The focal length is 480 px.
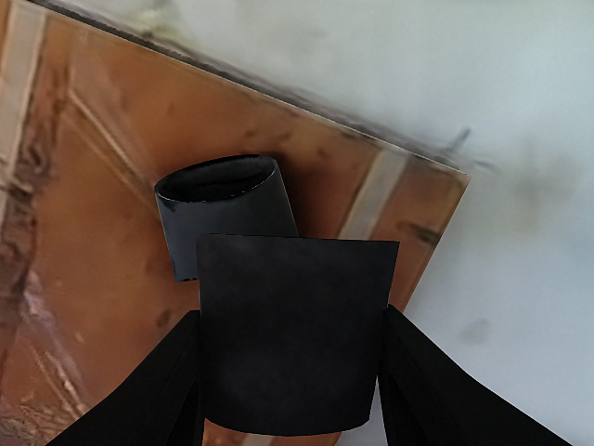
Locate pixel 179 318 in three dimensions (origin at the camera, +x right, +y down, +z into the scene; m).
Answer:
(-0.039, 0.032, 0.162)

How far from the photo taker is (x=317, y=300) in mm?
99

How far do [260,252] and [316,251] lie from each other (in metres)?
0.012

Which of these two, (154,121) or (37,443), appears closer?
(154,121)

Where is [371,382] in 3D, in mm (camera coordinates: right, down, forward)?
(16, 35, 105)

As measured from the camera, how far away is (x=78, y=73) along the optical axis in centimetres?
13.7

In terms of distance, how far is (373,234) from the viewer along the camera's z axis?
0.156 m

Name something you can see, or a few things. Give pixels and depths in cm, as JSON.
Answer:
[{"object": "black sleeve", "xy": [253, 289], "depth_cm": 9.9}]

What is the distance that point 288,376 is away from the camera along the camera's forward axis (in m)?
0.099

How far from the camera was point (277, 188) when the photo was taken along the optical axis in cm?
13.4

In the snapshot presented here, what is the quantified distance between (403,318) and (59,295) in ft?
0.380

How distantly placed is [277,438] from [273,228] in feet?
0.287

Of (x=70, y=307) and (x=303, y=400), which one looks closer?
(x=303, y=400)

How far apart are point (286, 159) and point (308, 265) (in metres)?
0.056

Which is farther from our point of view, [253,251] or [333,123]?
[333,123]

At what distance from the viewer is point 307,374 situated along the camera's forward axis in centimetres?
10.0

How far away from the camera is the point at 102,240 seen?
0.153 metres

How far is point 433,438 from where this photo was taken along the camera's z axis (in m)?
0.072
